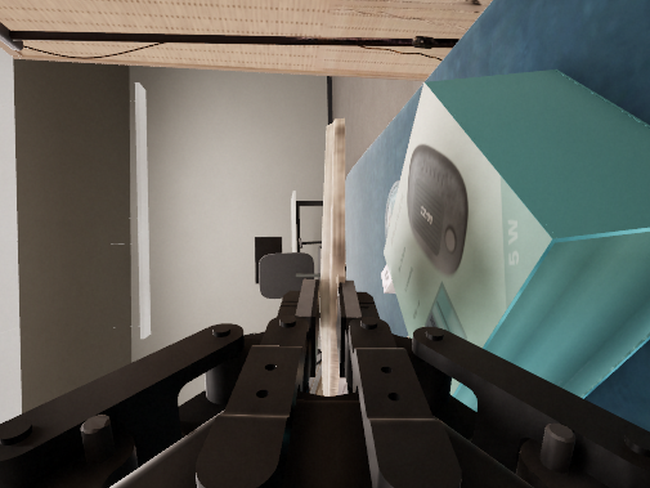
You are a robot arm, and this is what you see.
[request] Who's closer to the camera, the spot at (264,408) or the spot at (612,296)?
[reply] spot at (264,408)
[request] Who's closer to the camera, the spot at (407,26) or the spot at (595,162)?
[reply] spot at (595,162)
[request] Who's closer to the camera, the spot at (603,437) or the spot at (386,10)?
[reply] spot at (603,437)
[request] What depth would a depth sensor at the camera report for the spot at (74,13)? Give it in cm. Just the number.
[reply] 103.4
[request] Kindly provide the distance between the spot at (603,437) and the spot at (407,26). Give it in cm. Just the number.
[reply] 129.3
